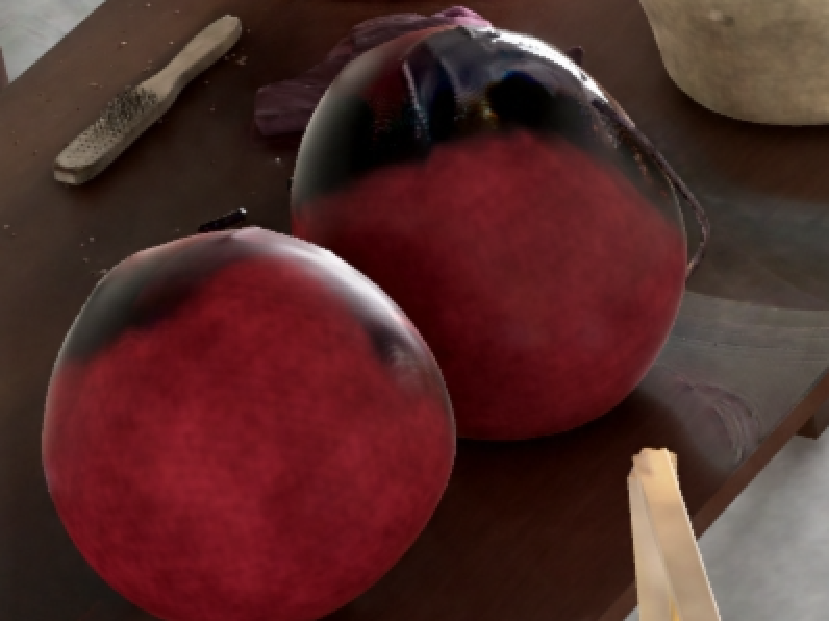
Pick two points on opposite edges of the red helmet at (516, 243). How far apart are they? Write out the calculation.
True size ≈ 28.9 cm
Edges: (360, 55), (635, 386)
Size in pixels = √((635 − 360)² + (386 − 55)²) = 430 px
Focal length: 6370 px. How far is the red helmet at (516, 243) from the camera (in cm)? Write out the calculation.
Depth = focal length × true size / size in pixels = 6370 × 28.9 / 430 = 428.1 cm
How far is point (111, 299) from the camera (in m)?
4.107
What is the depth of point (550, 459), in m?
4.295
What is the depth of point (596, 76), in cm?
469.6
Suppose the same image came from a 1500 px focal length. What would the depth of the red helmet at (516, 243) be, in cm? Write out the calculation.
Depth = focal length × true size / size in pixels = 1500 × 28.9 / 430 = 100.8 cm
